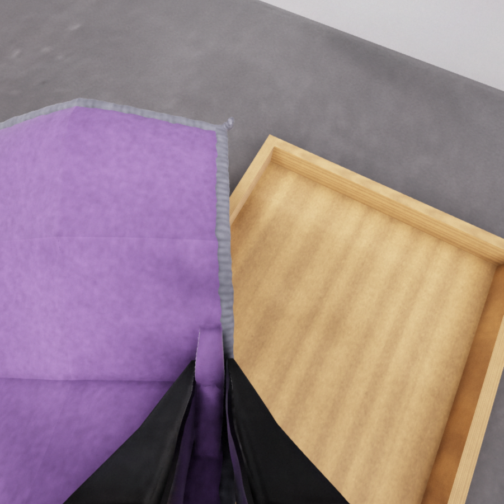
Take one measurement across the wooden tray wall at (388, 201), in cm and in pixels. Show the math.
Actual size ≈ 1.9 cm
Endpoints: (383, 213), (394, 190)
Size in pixels = √((394 - 383)² + (213 - 190)²) = 25 px
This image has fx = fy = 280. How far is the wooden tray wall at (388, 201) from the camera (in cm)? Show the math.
Depth = focal length · actual size / size in pixels = 280 · 1.9 / 25 = 21.3 cm
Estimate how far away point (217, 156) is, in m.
0.112
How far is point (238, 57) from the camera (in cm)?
27.4
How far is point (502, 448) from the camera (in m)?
0.180
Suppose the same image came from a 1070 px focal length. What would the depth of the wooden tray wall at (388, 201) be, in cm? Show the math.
Depth = focal length · actual size / size in pixels = 1070 · 1.9 / 25 = 81.3 cm
